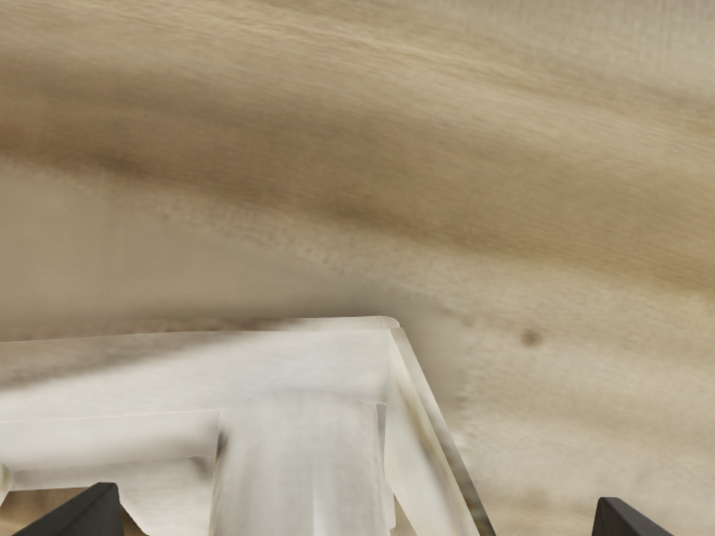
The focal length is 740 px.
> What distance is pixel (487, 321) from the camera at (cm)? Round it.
13 cm or so.
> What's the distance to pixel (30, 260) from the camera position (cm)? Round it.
About 13 cm.
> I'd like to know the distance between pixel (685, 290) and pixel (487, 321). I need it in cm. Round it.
About 3 cm apart.
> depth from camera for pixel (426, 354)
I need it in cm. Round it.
13 cm from the camera.
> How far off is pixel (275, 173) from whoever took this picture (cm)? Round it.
Maybe 12 cm.
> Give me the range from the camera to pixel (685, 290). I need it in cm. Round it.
12 cm.
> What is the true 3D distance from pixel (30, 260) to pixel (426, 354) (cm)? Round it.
Estimated: 7 cm.
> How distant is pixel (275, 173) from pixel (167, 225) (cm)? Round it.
Just about 2 cm.
